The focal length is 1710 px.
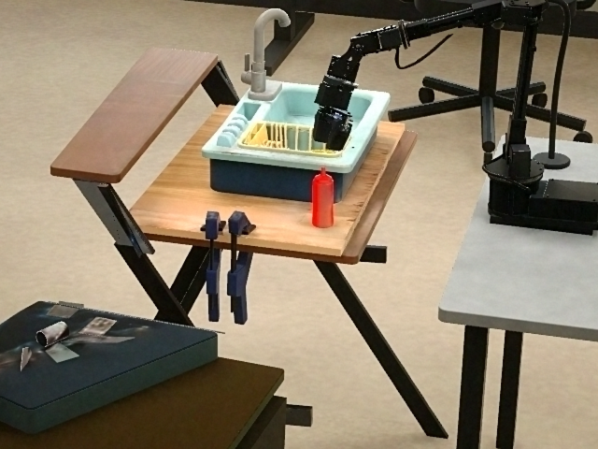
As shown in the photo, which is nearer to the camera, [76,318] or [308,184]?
[76,318]

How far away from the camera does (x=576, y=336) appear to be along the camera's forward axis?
2610 millimetres

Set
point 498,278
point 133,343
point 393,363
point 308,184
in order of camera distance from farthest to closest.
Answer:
point 393,363
point 308,184
point 498,278
point 133,343

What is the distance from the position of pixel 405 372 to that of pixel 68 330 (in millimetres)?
1150

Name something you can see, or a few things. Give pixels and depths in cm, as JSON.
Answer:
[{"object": "dark blue case", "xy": [14, 359], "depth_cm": 252.9}, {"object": "roll", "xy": [51, 338], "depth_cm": 256.1}, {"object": "yellow dish rack", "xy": [260, 133], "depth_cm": 303.3}, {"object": "clamp", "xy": [239, 310], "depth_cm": 288.4}, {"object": "red ketchup bottle", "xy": [324, 214], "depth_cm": 285.6}]

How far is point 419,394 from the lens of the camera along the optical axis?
11.757 feet

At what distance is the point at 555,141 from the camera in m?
3.328

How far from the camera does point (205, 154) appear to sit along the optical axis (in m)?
2.959

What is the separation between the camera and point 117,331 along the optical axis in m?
2.618

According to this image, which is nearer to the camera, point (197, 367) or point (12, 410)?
point (12, 410)

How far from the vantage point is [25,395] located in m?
2.433

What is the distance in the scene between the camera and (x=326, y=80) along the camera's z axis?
2.845 meters

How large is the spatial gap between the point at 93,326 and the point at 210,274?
0.278 m

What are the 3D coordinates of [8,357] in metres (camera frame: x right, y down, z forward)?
(-0.430, 0.197, 2.533)

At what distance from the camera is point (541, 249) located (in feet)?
9.391

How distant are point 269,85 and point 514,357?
0.769 metres

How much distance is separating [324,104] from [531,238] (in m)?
0.422

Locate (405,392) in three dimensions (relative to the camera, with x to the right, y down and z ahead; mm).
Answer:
(225, 353, 3586)
